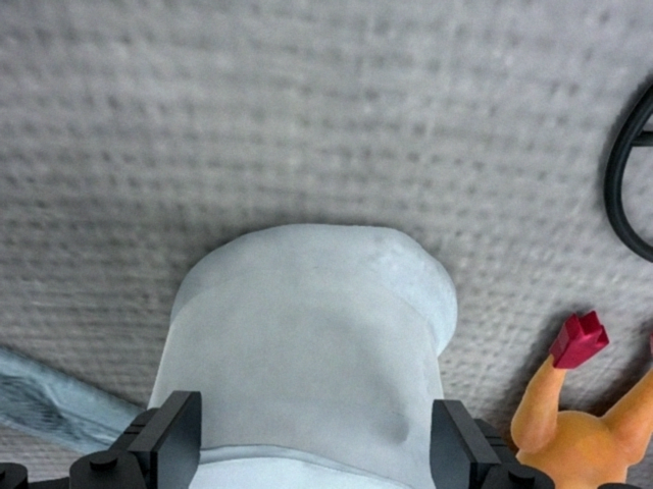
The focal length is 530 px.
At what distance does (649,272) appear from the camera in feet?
0.747

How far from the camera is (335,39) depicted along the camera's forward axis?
0.523 ft

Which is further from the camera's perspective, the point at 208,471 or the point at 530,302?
the point at 530,302

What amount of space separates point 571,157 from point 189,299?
0.153 meters

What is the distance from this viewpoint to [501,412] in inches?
12.52

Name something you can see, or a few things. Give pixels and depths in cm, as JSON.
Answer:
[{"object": "black paper towel holder", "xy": [635, 132], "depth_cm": 17.3}]

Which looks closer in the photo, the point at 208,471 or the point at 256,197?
the point at 208,471

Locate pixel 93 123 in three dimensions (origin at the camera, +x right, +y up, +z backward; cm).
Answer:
(-8.0, 4.2, -18.3)

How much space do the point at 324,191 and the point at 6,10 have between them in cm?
11.4

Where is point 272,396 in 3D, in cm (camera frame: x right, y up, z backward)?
(-1.6, -4.6, -15.9)

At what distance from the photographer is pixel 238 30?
0.158 metres

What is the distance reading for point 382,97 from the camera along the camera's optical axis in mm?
173

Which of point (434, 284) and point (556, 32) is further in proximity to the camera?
point (434, 284)

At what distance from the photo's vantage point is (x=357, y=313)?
185 mm

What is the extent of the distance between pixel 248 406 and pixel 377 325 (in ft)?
0.173

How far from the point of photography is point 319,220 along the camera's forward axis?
0.212 m

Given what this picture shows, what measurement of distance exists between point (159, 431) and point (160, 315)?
5.82 inches

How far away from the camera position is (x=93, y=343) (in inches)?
10.99
